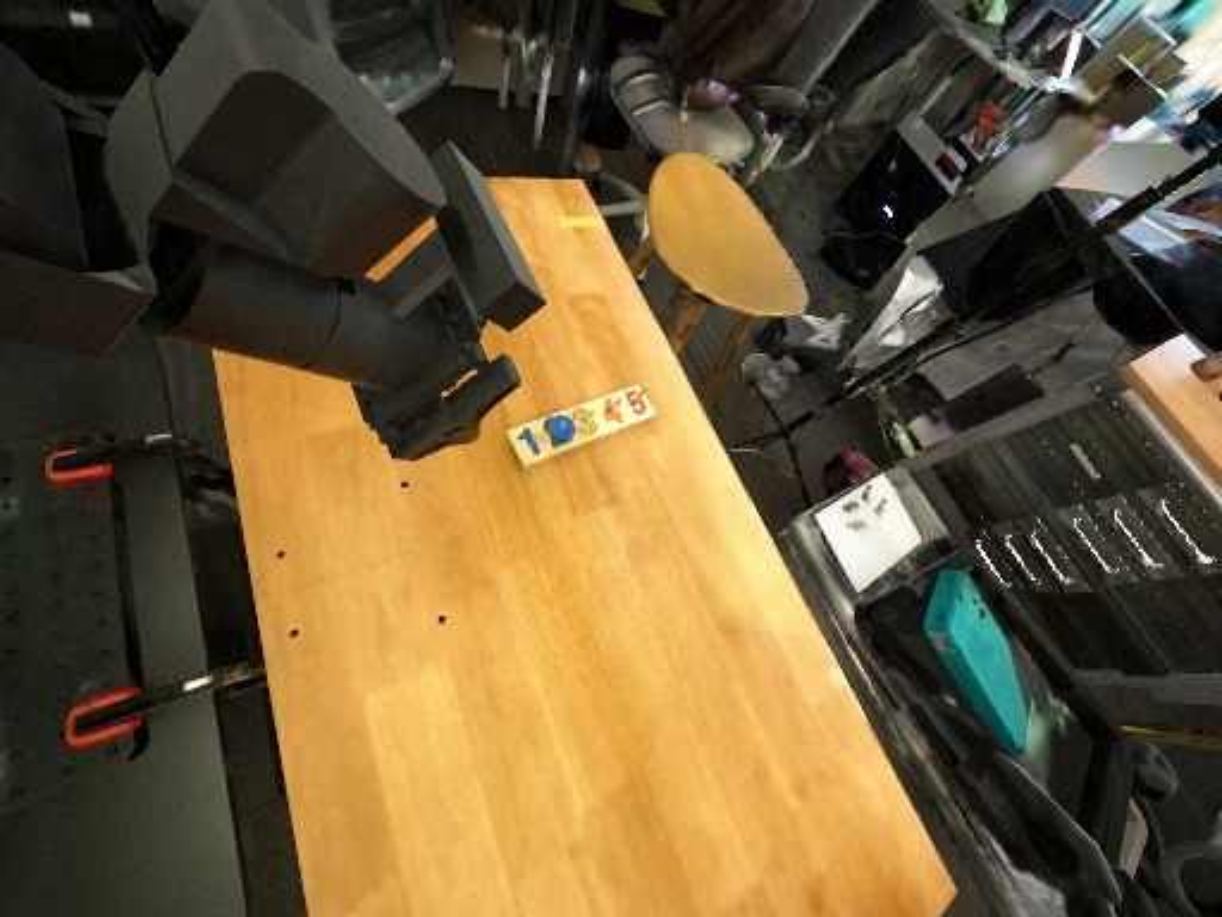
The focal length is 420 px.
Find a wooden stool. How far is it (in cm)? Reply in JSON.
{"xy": [686, 208], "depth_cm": 81.5}
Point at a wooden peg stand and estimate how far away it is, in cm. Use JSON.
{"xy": [619, 416], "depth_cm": 60.0}
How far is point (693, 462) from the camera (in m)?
0.62
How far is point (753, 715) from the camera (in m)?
0.50
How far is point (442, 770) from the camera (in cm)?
39.3
